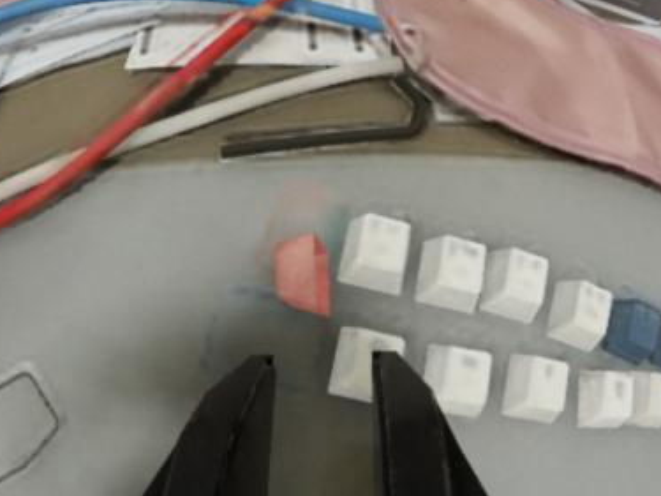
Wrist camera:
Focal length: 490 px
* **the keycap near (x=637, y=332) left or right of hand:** right
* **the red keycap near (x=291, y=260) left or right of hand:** left
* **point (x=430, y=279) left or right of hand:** right
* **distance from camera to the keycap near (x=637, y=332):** 13.9 centimetres
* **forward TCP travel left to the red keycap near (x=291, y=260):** 3.0 centimetres
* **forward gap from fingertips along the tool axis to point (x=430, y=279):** 3.9 centimetres
